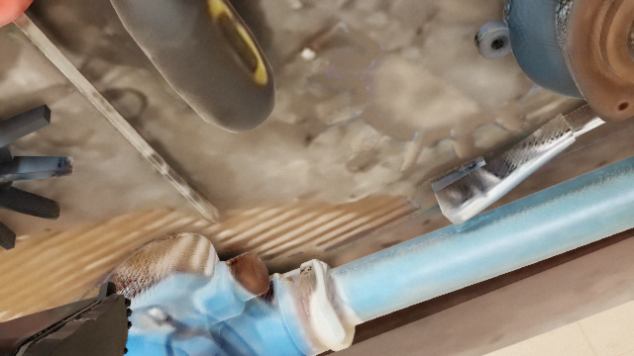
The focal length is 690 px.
How far is the black fan impeller at (46, 210) located from the red-orange screwdriver at (20, 18)? I need it in cm.

9.0

What depth does the camera see the red-orange screwdriver at (20, 18) at? I need it in cm.

19.3

In this image, is the black fan impeller at (46, 210) over 54 centimetres away from the camera? Yes or no?

No.

What's the as-the-crow-flies distance from the surface at (479, 143) to the surface at (246, 82)? I need it in cm.

12.1

Is the distance from the camera to the surface at (332, 217) smaller than the distance from the camera to the surface at (264, 81)? Yes or no?

No.

What is the Euclidean distance between the surface at (294, 56) and the surface at (332, 217)? I need it in cm.

9.4

Can you tell if the surface at (294, 56) is closer to the camera than the surface at (479, 143)? Yes or no?

Yes.

